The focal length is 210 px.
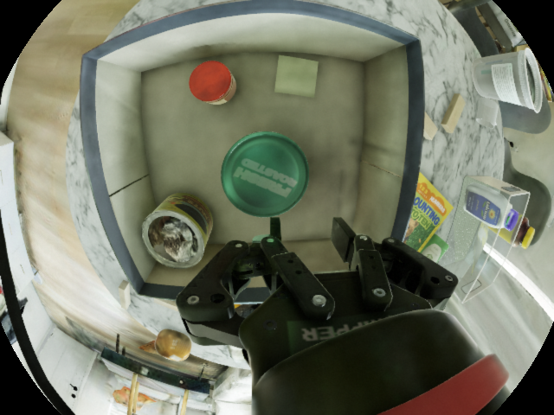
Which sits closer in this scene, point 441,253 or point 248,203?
point 248,203

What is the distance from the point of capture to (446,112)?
0.802ft

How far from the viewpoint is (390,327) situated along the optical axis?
0.03 meters

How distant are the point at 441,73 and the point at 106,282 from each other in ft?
2.55

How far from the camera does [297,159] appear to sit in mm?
194

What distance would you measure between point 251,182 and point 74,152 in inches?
12.76

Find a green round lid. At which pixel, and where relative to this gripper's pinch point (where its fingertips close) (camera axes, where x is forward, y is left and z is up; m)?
(249,178), offset (0.027, 0.050, 0.045)

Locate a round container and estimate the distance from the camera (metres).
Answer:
(198, 222), 0.233 metres

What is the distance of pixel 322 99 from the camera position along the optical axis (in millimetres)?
233

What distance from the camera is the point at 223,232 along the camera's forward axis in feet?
0.97

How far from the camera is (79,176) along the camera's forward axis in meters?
0.23

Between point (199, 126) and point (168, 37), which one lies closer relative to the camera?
point (168, 37)

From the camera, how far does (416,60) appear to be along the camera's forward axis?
123 millimetres

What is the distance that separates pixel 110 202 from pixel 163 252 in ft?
0.36

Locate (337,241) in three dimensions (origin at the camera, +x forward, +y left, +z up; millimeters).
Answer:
(154, -47, -27)

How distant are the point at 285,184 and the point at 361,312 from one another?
151mm

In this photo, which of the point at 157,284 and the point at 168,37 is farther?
the point at 157,284

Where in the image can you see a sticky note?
(304, 73)

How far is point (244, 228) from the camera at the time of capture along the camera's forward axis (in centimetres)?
29.8

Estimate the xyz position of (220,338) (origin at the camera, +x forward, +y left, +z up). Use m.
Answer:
(0.069, 0.023, -0.052)

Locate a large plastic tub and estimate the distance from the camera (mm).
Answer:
(479,90), 217 mm
